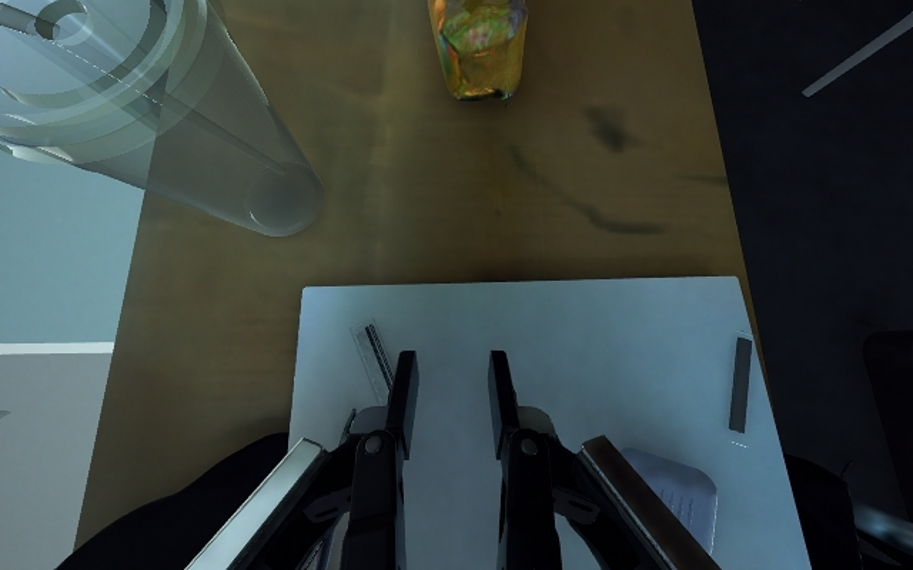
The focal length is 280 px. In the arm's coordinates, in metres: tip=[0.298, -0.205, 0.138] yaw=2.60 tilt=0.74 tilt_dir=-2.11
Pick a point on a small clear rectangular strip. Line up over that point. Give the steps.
Small clear rectangular strip: at (373, 349)
Where the gripper would land: (454, 355)
Error right in the image ~ -0.051 m
Error up in the image ~ 0.004 m
Image right, in the arm's axes = (cos(yaw), sin(yaw)) = (cos(2.60), sin(2.60)) = (-0.857, 0.516)
Image up, in the arm's axes = (-sin(yaw), cos(yaw)) = (-0.516, -0.857)
Move = error right * image right + error up * image up = -0.051 * (-0.857, 0.516) + 0.004 * (-0.516, -0.857) = (0.042, -0.030) m
Target = tip + move = (0.298, -0.205) + (0.042, -0.030) = (0.340, -0.235) m
Distance to move = sqrt(0.042**2 + (-0.030)**2) = 0.052 m
Lined up before the move (within 0.02 m)? 0.052 >= 0.02, so no
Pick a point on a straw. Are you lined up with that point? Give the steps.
Straw: at (40, 27)
Where the gripper would land: (454, 355)
Error right in the image ~ -0.137 m
Error up in the image ~ 0.113 m
Image right, in the arm's axes = (cos(yaw), sin(yaw)) = (cos(2.60), sin(2.60)) = (-0.857, 0.516)
Image up, in the arm's axes = (-sin(yaw), cos(yaw)) = (-0.516, -0.857)
Move = error right * image right + error up * image up = -0.137 * (-0.857, 0.516) + 0.113 * (-0.516, -0.857) = (0.059, -0.168) m
Target = tip + move = (0.298, -0.205) + (0.059, -0.168) = (0.357, -0.373) m
Distance to move = sqrt(0.059**2 + (-0.168)**2) = 0.178 m
Lined up (within 0.02 m)? 0.178 >= 0.02, so no
